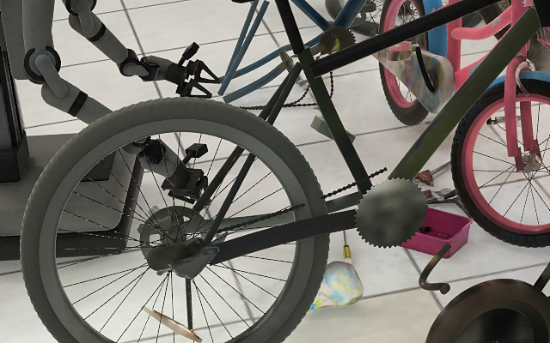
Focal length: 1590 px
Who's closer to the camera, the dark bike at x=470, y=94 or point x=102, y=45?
Closer: the dark bike at x=470, y=94
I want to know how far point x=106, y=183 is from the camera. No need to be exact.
That's 4.2 m.
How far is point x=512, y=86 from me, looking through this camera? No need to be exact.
Depth: 4.0 m.
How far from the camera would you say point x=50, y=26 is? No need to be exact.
Around 3.8 m.
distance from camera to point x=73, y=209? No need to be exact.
Depth: 4.1 m.
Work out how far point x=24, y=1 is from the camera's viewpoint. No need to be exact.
3.8 m or so.
